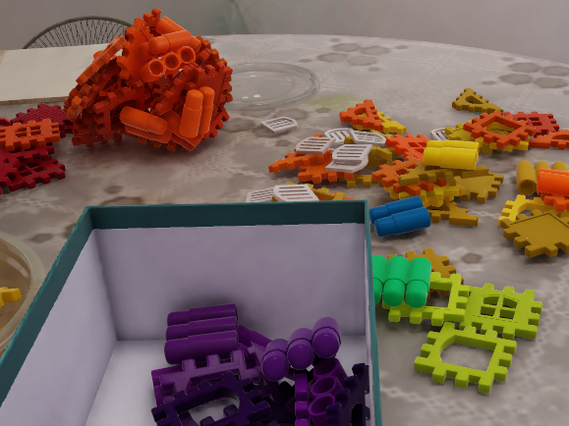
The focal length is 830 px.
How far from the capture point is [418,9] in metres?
2.051

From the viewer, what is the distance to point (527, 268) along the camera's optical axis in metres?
0.588

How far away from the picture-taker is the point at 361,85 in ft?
3.106

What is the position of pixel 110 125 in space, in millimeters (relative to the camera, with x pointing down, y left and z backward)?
(-79, 157, -782)

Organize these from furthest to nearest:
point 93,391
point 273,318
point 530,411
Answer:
point 273,318
point 93,391
point 530,411

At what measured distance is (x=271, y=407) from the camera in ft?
1.468

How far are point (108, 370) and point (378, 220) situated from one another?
23.4cm

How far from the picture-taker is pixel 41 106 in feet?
2.909

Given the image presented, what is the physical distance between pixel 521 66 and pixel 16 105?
57.5cm

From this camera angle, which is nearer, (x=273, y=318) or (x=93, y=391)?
(x=93, y=391)

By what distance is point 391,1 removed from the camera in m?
2.064

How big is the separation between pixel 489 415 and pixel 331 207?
0.490ft

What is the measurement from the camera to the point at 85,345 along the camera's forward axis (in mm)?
475

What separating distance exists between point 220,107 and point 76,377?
0.414 meters

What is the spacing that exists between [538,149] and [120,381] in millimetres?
458

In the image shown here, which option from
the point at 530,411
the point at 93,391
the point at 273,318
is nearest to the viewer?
the point at 530,411

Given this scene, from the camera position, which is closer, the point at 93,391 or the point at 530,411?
the point at 530,411

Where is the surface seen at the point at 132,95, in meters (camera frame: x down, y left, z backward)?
(-0.105, 0.136, -0.770)

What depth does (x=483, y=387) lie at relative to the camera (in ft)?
1.540

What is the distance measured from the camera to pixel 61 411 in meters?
0.433

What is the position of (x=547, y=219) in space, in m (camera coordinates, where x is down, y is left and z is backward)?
(0.005, -0.202, -0.625)

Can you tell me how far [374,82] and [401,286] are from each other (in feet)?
1.529
